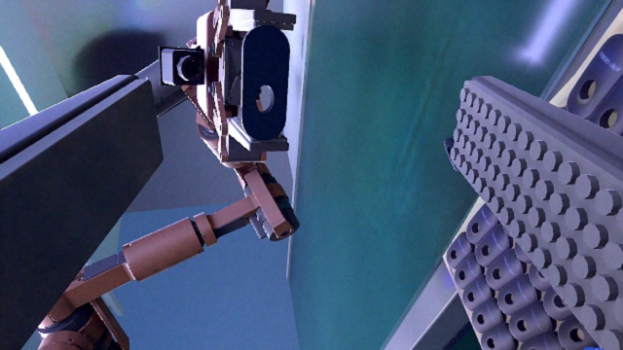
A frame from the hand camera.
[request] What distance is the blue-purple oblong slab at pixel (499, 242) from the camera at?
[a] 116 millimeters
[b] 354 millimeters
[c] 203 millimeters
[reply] [b]
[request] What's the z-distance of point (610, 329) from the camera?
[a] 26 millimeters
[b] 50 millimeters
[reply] [b]
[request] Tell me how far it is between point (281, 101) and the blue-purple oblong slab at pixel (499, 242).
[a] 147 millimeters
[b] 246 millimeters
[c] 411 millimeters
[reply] [b]
